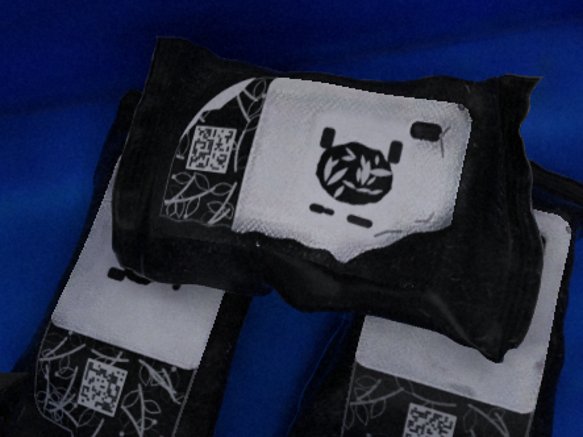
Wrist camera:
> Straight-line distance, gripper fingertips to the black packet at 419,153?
Around 11.9 centimeters
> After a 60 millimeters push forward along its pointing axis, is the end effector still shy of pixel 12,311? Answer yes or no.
Yes
